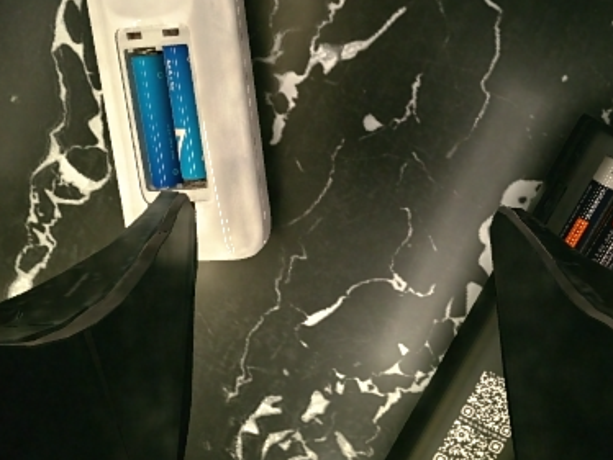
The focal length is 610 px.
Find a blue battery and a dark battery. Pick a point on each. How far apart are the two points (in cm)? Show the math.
Blue battery: at (151, 99), depth ≈ 19.4 cm
Dark battery: at (576, 233), depth ≈ 19.2 cm
Difference across the image ≈ 14.0 cm
Depth difference = 19.4 − 19.2 = 0.2 cm
Distance = √(difference across the image² + depth difference²) = √(14.0² + 0.2²) = 14.0 cm
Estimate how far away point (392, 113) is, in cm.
20.5
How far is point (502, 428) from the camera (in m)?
0.207
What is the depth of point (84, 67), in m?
0.217
